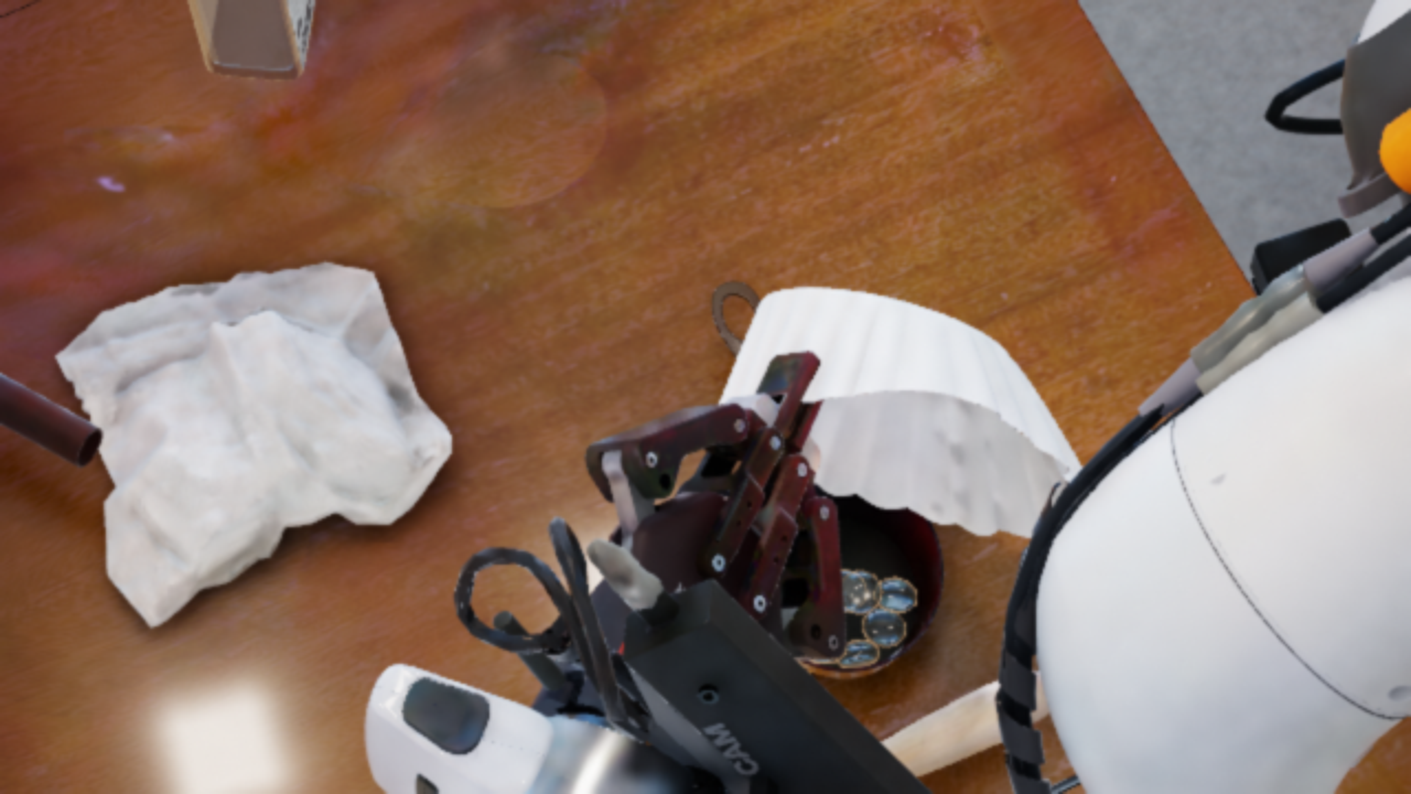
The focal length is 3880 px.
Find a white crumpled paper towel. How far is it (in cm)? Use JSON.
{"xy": [265, 371], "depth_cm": 158.7}
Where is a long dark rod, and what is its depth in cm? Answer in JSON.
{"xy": [23, 415], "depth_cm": 155.4}
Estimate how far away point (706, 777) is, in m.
1.311
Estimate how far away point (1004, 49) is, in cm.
168.1
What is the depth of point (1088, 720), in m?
1.111
